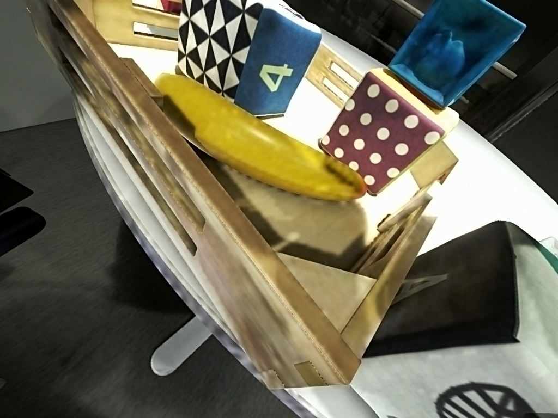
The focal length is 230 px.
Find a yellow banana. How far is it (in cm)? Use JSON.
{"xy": [222, 122], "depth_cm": 13.1}
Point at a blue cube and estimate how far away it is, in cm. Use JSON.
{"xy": [443, 75], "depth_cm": 15.9}
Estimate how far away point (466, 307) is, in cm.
7.1
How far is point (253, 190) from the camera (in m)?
0.15
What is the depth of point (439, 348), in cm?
6.9
